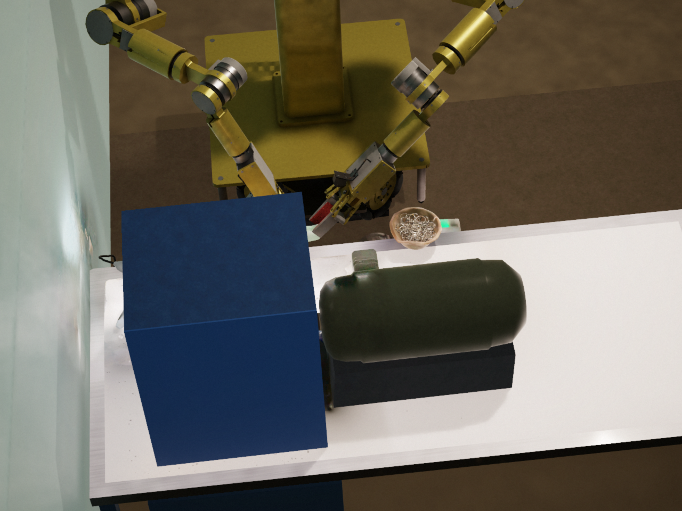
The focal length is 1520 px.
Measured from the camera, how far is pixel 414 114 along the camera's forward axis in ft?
9.883

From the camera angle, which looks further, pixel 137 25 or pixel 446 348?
pixel 137 25

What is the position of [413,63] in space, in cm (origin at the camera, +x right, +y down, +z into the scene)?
(14.3, -37.9, 299.8)

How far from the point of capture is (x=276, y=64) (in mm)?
3708

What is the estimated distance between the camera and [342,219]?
3066mm

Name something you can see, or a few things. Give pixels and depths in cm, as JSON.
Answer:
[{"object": "dark green cylinder", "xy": [389, 296], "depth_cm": 282.5}]

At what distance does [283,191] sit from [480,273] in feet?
2.912

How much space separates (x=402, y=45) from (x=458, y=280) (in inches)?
41.72

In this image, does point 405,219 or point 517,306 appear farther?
point 405,219

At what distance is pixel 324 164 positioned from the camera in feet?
11.464

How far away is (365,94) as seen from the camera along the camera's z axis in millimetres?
3632

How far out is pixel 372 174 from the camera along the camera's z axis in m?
3.027

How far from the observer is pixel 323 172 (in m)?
3.478

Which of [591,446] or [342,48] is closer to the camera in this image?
[591,446]

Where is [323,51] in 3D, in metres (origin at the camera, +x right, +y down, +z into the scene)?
(-0.039, -0.458, 3.422)

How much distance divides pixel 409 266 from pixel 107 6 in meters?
0.815

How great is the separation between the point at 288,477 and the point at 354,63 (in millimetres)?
1228

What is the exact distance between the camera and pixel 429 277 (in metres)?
2.848
